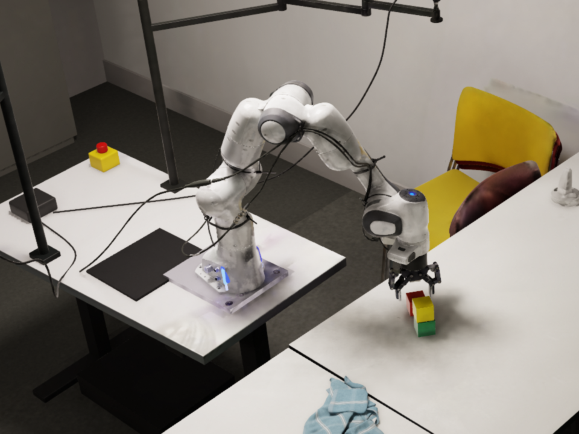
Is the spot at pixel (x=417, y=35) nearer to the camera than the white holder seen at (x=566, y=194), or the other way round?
The white holder seen at (x=566, y=194)
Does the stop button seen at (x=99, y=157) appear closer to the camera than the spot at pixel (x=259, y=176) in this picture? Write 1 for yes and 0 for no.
0
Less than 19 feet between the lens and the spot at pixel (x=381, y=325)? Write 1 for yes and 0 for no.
1
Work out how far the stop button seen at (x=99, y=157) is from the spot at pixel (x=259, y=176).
3.2 feet
